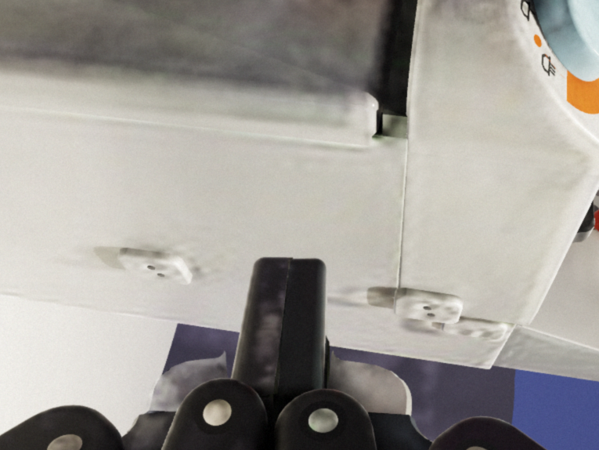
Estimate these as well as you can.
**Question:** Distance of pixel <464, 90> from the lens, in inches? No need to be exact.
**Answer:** 9 inches

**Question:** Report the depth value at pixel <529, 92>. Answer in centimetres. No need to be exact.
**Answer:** 21 centimetres

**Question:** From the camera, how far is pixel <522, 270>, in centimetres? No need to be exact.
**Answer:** 30 centimetres

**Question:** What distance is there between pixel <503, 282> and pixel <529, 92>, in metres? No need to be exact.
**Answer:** 0.13 metres

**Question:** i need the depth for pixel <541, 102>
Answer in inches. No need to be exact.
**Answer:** 8 inches

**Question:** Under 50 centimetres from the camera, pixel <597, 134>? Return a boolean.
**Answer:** True

